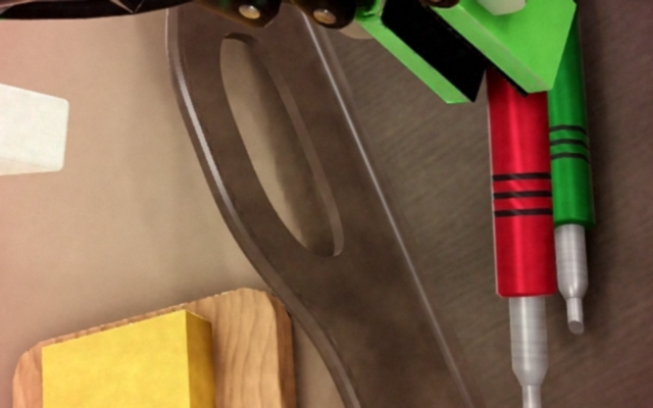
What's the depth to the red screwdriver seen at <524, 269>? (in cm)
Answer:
54.1
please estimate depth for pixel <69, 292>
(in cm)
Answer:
74.4
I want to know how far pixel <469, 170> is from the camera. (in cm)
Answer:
68.0
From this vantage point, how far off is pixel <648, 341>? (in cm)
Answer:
63.7
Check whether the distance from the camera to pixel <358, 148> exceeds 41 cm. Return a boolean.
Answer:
True
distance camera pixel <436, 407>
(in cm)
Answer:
65.1
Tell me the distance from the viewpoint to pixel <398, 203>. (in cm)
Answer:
68.9
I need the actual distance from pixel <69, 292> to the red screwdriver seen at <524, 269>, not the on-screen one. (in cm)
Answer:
23.8
